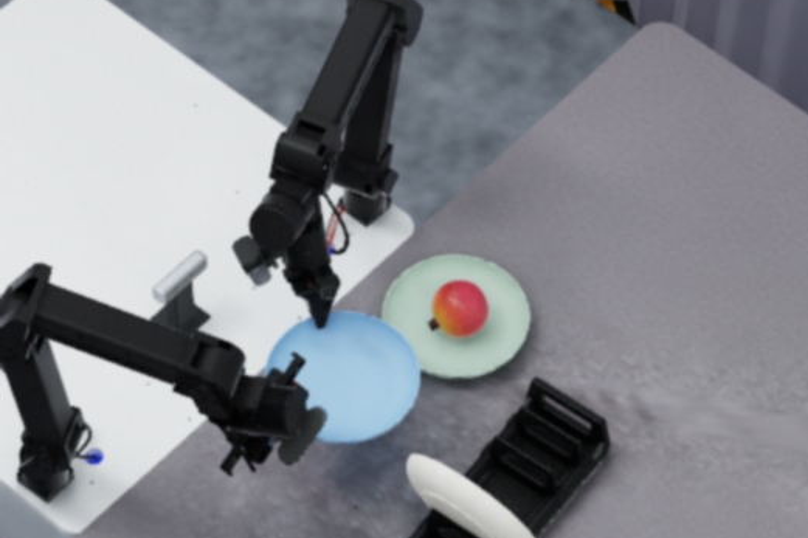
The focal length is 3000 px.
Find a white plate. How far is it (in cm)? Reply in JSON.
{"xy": [458, 503], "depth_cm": 375.0}
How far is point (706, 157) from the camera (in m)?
4.293
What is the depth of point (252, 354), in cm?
407.6
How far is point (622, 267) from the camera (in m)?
4.180
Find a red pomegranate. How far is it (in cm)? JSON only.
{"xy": [455, 312], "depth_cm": 403.6}
